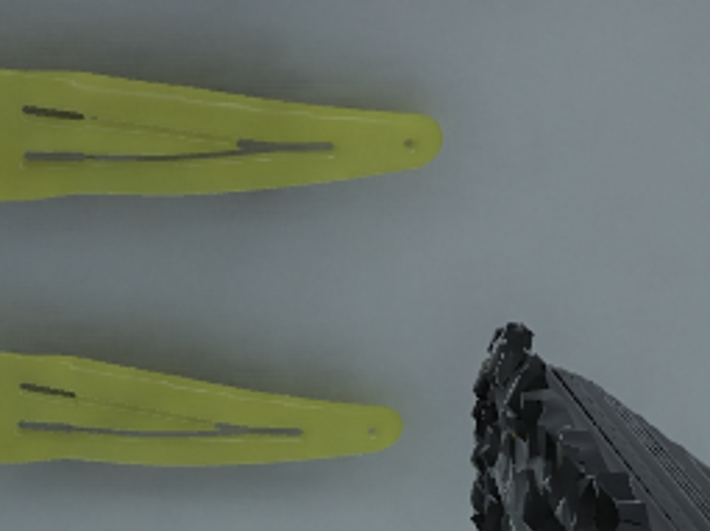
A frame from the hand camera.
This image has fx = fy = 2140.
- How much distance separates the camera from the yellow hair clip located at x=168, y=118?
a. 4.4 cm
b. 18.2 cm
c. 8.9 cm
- b
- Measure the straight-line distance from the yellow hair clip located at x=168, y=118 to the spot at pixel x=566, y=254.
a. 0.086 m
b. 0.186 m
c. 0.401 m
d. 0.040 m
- d
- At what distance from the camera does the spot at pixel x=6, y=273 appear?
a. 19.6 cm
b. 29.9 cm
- a
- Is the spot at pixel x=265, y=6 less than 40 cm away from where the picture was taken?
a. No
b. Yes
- b
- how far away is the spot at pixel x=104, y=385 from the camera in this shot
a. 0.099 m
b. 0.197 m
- b
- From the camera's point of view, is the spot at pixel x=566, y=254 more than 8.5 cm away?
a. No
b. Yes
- b
